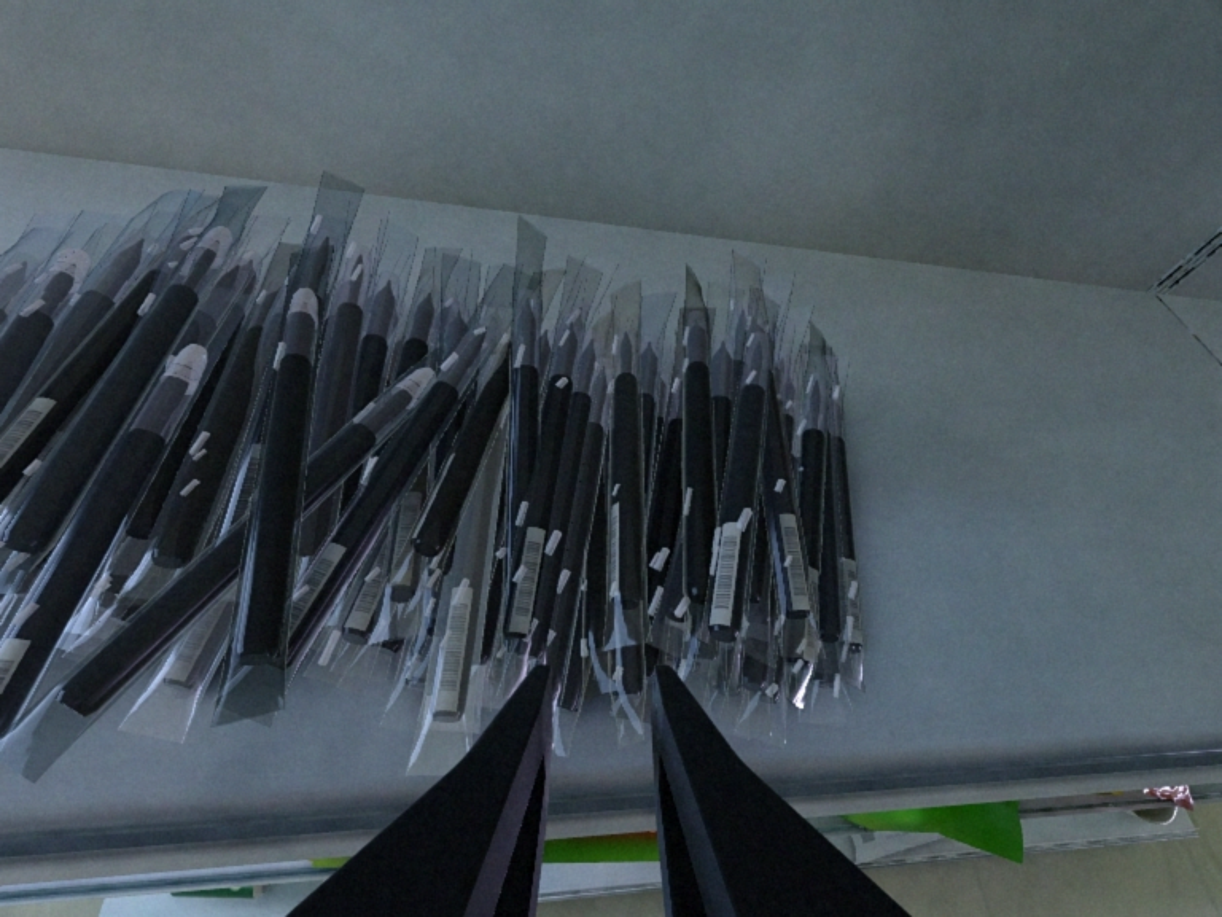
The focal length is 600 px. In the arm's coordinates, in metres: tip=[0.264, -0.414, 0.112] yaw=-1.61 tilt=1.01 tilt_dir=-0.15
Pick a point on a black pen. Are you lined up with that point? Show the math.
Black pen: pixel (277, 515)
Going straight down, the gripper lands at: (560, 747)
Error right in the image ~ -0.075 m
Error up in the image ~ 0.043 m
Image right, in the arm's axes = (cos(yaw), sin(yaw)) = (cos(-1.61), sin(-1.61)) = (-0.039, -0.999)
Image up, in the arm's axes = (-sin(yaw), cos(yaw)) = (0.999, -0.039)
Move = error right * image right + error up * image up = -0.075 * (-0.039, -0.999) + 0.043 * (0.999, -0.039) = (0.046, 0.073) m
Goal = tip + move = (0.264, -0.414) + (0.046, 0.073) = (0.310, -0.341) m
Distance to move = sqrt(0.046**2 + 0.073**2) = 0.086 m
Lined up (within 0.02 m)? 0.086 >= 0.02, so no
